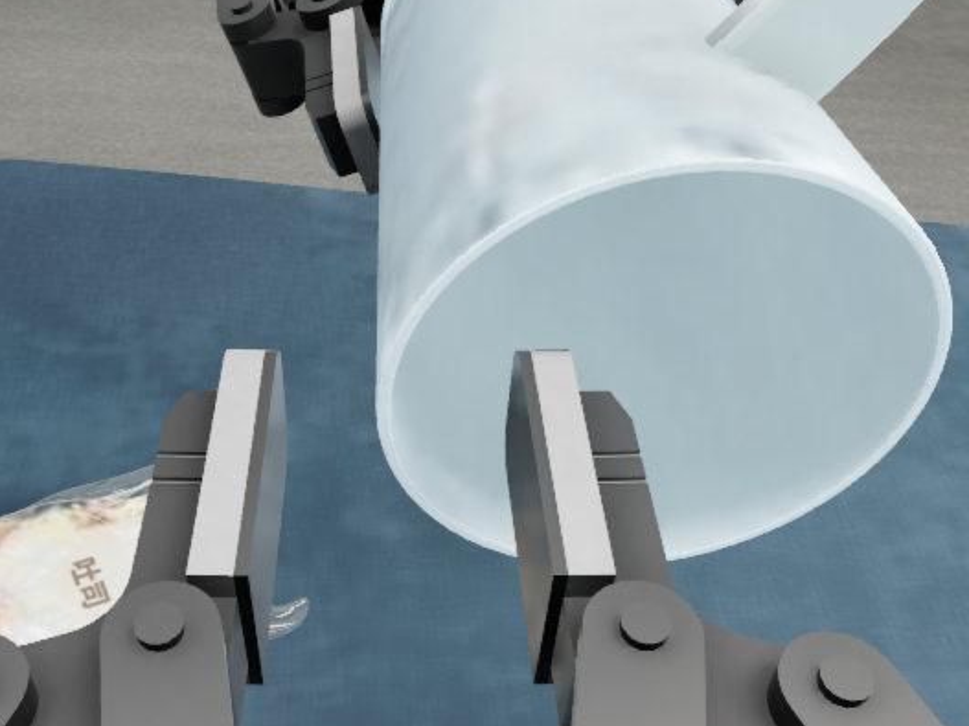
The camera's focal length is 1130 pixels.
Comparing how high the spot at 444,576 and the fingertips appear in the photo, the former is lower.
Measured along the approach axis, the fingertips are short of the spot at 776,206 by 2.2 inches.
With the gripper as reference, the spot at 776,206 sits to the right.
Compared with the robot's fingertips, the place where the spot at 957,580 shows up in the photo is lower.
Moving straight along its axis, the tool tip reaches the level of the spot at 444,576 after 6.9 inches.
